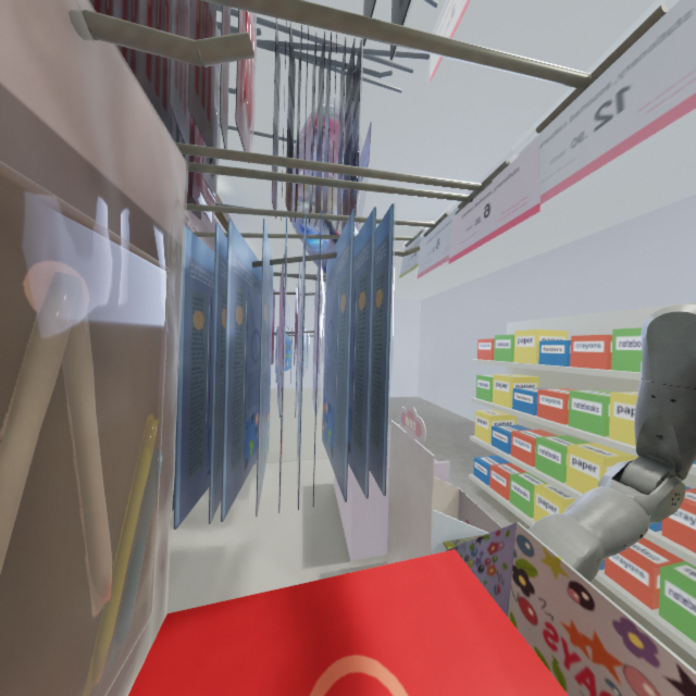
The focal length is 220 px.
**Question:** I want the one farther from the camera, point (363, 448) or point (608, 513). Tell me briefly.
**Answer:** Point (608, 513).

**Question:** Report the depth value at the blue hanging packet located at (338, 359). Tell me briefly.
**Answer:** Estimated at 16.6 centimetres.

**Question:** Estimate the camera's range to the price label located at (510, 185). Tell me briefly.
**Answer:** Estimated at 15.4 centimetres.

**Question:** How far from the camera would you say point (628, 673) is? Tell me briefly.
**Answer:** It's roughly 7.9 centimetres from the lens.

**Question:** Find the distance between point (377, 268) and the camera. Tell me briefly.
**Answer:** Maybe 16.2 centimetres.

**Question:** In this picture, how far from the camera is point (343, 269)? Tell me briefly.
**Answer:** About 16.0 centimetres.

